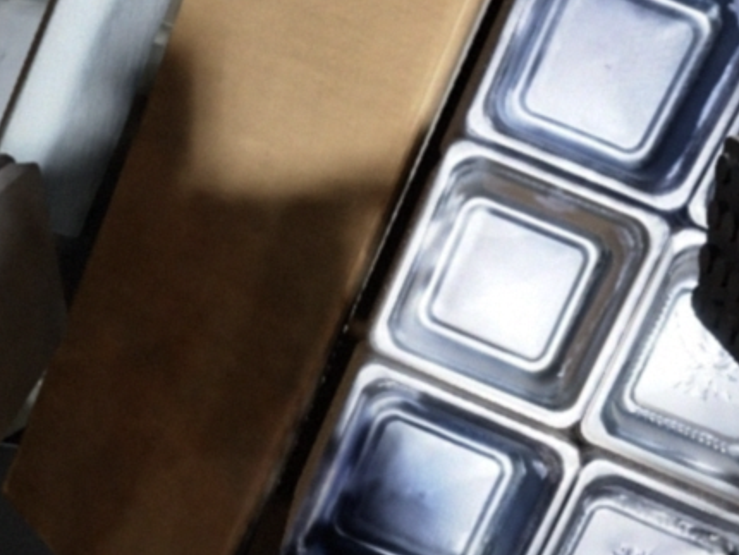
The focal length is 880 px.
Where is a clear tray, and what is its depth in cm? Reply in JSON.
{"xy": [518, 315], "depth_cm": 42.3}
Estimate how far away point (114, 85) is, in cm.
48.8
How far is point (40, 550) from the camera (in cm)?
91.6
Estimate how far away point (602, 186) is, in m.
0.38
